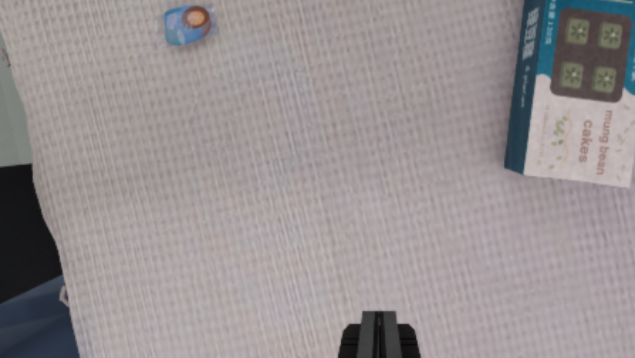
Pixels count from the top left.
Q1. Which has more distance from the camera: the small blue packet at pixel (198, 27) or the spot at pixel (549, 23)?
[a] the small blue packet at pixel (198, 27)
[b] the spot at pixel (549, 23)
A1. a

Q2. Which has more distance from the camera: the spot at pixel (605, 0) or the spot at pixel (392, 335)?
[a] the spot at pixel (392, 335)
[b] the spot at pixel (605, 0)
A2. b

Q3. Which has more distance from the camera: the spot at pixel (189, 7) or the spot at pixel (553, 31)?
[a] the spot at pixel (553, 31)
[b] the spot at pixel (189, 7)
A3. b

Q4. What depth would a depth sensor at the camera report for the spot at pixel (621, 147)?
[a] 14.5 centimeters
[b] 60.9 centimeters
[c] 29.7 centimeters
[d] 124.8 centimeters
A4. c

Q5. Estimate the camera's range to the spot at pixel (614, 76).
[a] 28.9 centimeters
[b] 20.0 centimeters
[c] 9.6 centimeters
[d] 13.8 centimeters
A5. a

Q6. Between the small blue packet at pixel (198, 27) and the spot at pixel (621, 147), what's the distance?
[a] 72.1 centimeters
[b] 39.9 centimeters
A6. b

